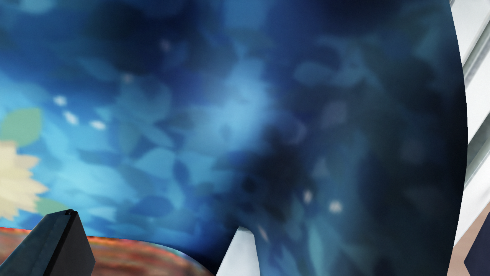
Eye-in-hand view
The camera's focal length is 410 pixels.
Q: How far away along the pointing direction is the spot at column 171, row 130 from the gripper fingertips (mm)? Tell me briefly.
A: 30 millimeters ahead.
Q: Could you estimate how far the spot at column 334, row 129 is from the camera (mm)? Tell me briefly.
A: That's 129 millimeters.
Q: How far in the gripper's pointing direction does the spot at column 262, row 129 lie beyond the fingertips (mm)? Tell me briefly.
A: Roughly 29 millimeters.
